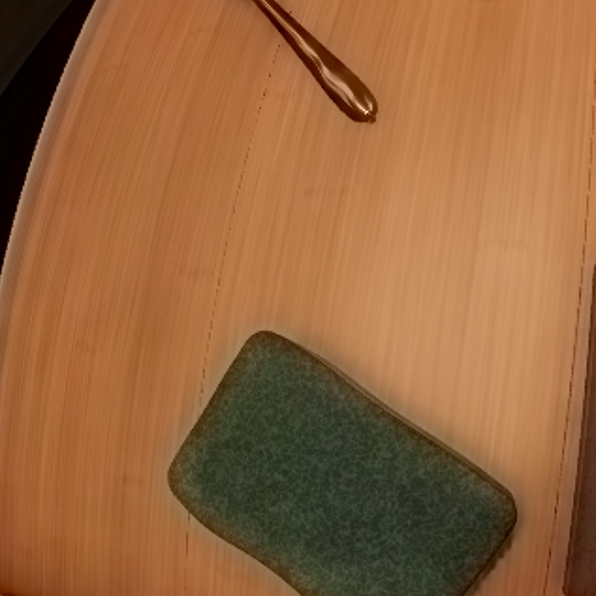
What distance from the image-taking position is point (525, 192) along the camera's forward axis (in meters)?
0.219

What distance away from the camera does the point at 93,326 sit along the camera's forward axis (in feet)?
0.903

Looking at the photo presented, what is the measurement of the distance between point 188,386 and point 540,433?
0.474 ft

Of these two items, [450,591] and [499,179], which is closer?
[450,591]

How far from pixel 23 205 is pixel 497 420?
27.5 cm

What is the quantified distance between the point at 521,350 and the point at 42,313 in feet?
0.758

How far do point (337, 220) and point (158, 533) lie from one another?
5.95 inches

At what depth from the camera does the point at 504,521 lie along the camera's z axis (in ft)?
0.552

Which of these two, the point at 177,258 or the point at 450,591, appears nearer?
the point at 450,591

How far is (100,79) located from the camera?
318mm

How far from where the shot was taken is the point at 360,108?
24.7cm

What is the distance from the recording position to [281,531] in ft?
0.634

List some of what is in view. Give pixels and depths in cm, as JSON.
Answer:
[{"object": "fork", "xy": [311, 49], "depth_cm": 26.4}]

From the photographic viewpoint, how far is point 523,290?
0.210 meters

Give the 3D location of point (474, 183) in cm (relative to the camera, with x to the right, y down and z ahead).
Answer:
(6.8, -4.7, 22.7)

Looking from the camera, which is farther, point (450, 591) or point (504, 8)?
point (504, 8)

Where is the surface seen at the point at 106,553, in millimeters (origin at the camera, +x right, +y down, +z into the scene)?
(-94, 110, 247)

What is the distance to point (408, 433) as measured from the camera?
0.186 meters
